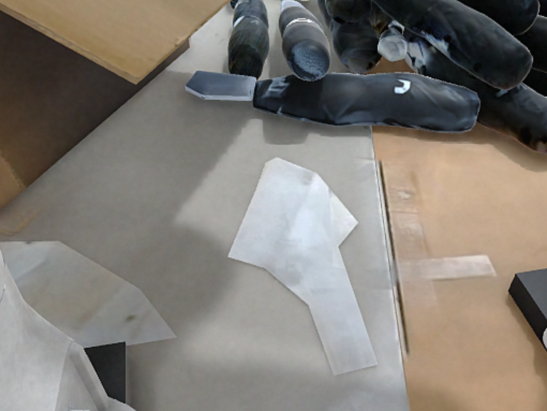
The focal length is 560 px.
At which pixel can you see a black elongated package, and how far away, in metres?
(428, 94), 0.582 metres

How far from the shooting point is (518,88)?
0.575 m

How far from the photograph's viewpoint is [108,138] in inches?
23.33

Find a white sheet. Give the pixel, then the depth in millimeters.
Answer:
(281, 216), 505 millimeters

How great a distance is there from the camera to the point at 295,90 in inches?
23.85

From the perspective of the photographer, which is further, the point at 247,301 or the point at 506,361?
the point at 247,301

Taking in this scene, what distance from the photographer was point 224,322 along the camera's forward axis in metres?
0.423

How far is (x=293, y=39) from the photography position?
567 mm

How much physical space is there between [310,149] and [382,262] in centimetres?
16.5

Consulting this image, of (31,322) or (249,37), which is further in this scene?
(249,37)

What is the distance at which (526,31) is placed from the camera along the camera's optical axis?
587 millimetres

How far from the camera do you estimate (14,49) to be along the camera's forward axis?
0.472 m

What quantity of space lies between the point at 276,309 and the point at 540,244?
0.783 feet

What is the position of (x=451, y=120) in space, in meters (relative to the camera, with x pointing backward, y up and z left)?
(-0.578, 0.089, -0.186)

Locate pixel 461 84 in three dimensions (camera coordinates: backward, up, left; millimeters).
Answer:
(-613, 135, -209)

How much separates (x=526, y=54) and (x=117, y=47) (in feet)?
1.350

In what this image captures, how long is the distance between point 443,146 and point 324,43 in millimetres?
164

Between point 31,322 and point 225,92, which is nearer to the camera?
point 31,322

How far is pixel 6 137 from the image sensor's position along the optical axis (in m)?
0.492
